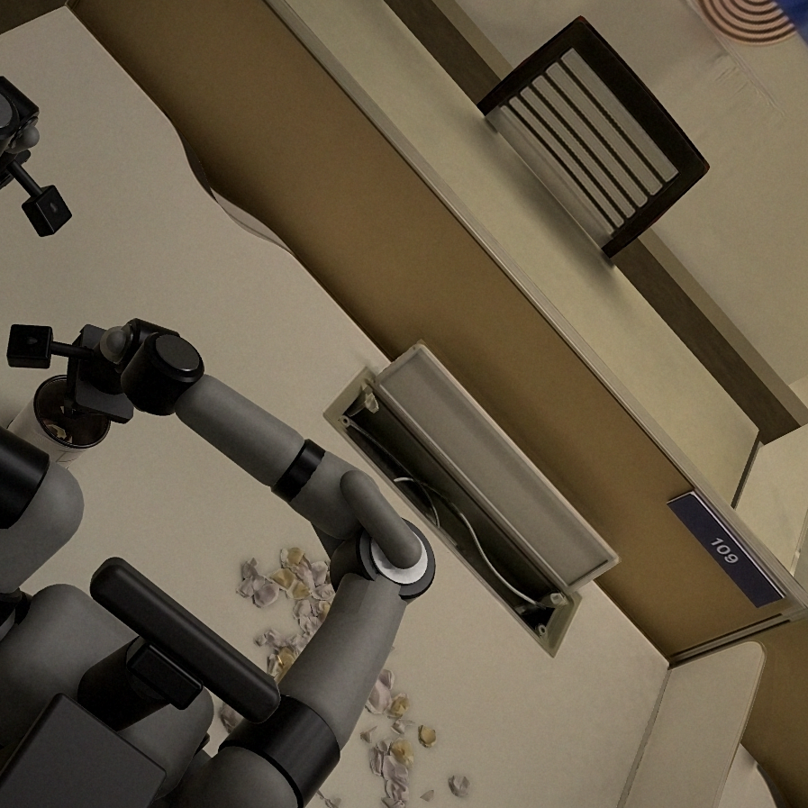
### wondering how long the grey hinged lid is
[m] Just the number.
0.46

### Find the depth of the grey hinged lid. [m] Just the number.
1.83

